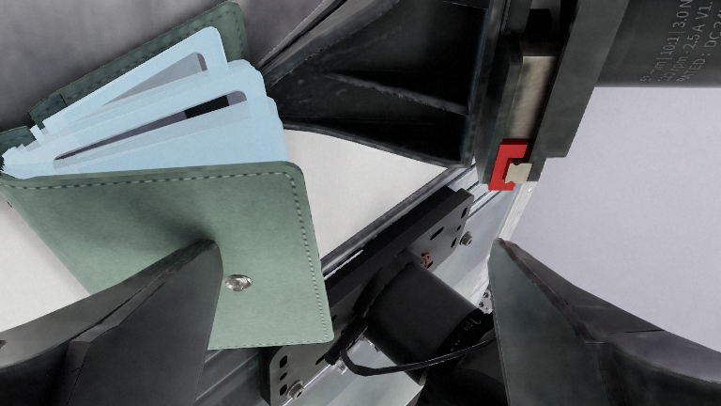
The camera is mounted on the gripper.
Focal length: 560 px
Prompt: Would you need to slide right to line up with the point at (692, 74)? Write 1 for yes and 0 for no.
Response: 1

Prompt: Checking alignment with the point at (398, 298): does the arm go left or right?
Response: right

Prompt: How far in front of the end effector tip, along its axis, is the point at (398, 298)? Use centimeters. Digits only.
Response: 8.4

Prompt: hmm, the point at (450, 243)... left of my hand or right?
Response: right

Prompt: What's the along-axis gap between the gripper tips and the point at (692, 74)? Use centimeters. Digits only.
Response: 3.6

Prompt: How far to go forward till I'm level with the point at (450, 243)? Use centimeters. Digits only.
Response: 16.3

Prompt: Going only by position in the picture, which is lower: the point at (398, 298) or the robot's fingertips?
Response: the point at (398, 298)

